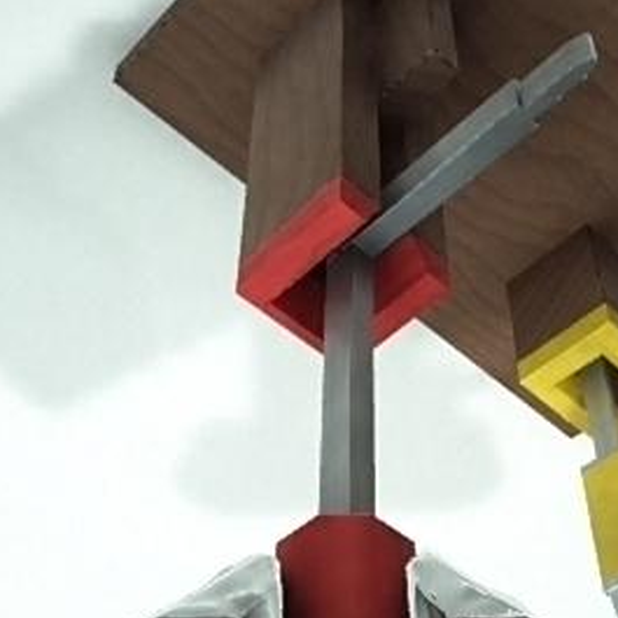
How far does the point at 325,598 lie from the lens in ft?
0.406

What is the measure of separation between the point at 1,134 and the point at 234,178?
5.0cm

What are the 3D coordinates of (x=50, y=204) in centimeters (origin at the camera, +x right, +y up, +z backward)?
(-5.8, 2.3, -26.8)

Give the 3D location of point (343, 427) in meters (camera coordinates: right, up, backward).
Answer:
(0.005, -0.016, -0.152)

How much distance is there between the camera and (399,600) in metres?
0.126

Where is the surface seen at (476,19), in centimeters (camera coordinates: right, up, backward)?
(3.3, 5.5, -23.1)

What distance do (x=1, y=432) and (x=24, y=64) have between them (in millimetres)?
112

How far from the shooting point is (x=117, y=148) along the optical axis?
0.259 metres

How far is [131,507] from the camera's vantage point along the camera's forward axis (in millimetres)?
335

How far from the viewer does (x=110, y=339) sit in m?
0.294

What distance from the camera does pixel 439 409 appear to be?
0.307m

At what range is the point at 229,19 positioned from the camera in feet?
0.762

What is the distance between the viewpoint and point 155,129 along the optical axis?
0.838 ft

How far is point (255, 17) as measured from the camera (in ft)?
0.761
